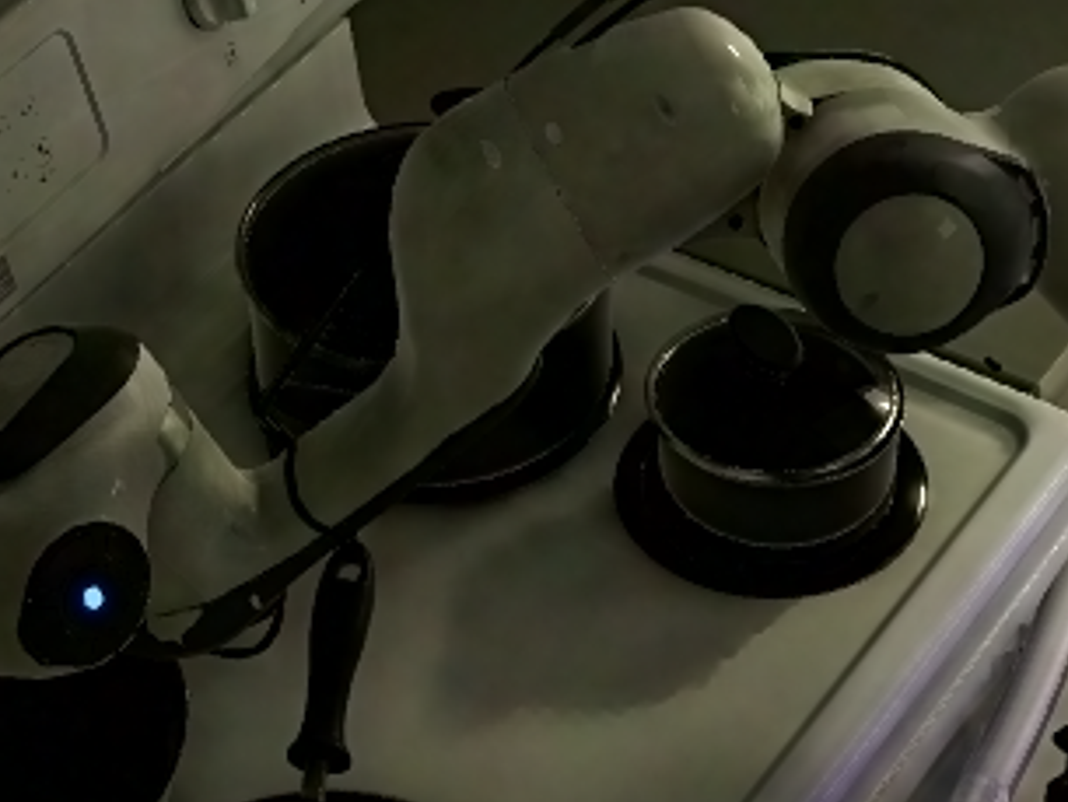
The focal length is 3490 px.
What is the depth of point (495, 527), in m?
2.103
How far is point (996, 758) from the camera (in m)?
2.028
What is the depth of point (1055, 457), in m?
2.132
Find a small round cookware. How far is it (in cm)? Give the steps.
Location: (786, 408)
Edges: (644, 383), (895, 406)
Size in pixels = √((895 − 644)² + (406 − 383)²) = 252 px
Actual size ≈ 14.9 cm
Depth = focal length × actual size / size in pixels = 3490 × 14.9 / 252 = 206.4 cm
